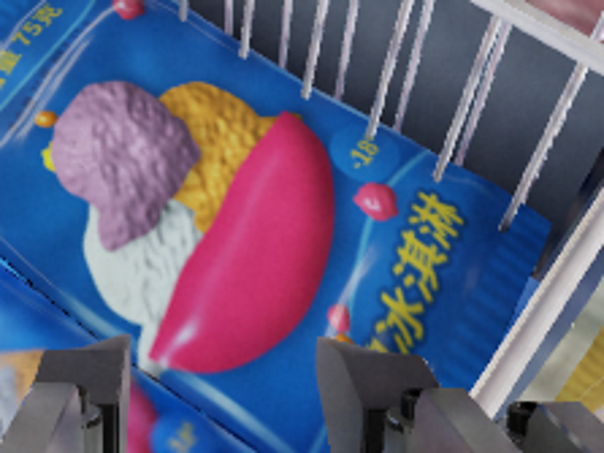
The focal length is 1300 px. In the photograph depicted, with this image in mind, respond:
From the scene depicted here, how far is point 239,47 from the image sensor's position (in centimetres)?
38.3

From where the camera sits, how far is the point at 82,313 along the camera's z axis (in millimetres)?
342

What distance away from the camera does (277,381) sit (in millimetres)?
332

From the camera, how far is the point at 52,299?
0.346m

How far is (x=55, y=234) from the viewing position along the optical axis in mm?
346

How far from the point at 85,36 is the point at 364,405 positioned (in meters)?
0.224

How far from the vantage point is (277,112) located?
1.212 ft

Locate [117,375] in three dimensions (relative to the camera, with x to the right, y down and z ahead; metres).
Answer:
(-0.026, 0.021, 0.187)

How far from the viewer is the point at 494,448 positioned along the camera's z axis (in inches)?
5.60

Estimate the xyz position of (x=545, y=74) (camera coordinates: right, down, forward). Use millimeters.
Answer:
(67, -42, 368)

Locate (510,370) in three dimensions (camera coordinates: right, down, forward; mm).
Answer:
(40, 27, 261)

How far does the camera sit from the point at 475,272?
1.179 feet

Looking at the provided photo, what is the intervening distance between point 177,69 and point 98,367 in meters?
0.193

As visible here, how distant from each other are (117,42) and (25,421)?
0.798 feet

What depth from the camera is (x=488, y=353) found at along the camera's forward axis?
351 mm
